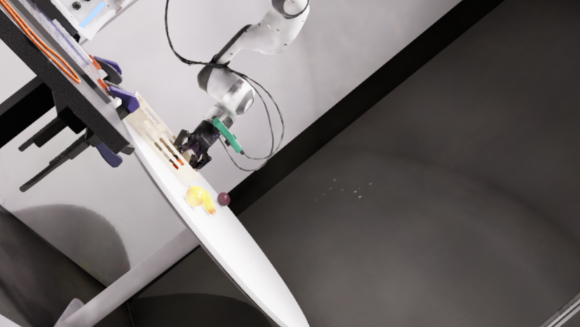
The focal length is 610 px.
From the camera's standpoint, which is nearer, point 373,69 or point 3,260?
point 3,260

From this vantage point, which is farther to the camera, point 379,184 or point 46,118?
point 379,184

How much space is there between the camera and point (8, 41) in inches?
41.91

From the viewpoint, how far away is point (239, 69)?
2.66 metres

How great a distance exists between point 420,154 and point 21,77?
1.65 meters

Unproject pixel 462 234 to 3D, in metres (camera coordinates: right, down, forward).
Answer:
(0.632, 0.260, 2.222)

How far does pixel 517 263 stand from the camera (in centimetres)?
202.9

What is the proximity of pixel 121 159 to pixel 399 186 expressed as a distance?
55.56 inches

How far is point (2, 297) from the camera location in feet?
6.72

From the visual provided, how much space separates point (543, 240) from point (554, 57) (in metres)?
0.94

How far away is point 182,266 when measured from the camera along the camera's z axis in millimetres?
2961

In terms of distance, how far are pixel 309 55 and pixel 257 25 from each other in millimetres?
1056

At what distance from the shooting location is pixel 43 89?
54.57 inches

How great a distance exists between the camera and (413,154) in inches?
103.83

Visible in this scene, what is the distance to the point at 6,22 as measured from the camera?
41.33 inches

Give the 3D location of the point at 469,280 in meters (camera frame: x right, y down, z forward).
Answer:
(0.613, 0.400, 2.084)

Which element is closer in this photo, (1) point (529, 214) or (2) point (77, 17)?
(2) point (77, 17)
